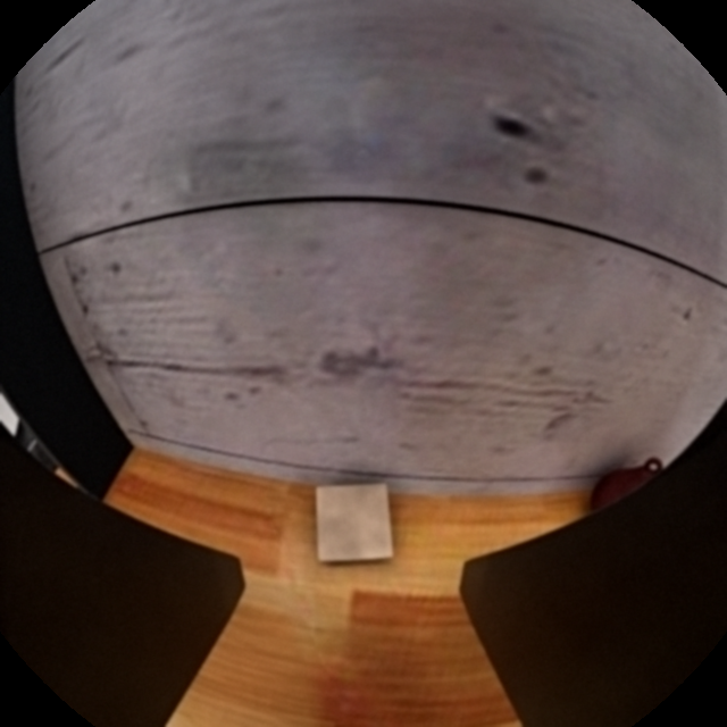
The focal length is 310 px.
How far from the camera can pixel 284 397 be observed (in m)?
0.103

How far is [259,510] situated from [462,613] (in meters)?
0.100

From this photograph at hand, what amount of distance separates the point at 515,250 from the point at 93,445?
196 mm

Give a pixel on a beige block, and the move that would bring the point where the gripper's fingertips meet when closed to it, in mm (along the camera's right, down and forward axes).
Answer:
(356, 517), offset (0, 4, 46)

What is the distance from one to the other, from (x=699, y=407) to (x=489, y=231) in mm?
141

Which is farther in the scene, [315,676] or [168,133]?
[315,676]

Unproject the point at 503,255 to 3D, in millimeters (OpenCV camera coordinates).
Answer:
(33, -25, 65)

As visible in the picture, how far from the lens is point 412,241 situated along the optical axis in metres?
0.066

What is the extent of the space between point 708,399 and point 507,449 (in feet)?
0.363

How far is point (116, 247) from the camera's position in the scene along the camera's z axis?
2.81 inches

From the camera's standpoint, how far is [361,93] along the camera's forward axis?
1.81 inches

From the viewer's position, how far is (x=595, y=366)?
0.262ft

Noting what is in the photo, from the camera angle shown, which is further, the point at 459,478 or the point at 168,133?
the point at 459,478

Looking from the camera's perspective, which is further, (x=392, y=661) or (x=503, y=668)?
(x=392, y=661)

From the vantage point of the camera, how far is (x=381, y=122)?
5.0 centimetres

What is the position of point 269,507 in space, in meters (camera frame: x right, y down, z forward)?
(-0.044, 0.067, 0.130)

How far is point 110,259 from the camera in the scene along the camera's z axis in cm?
7.4

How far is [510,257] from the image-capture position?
6.5 centimetres
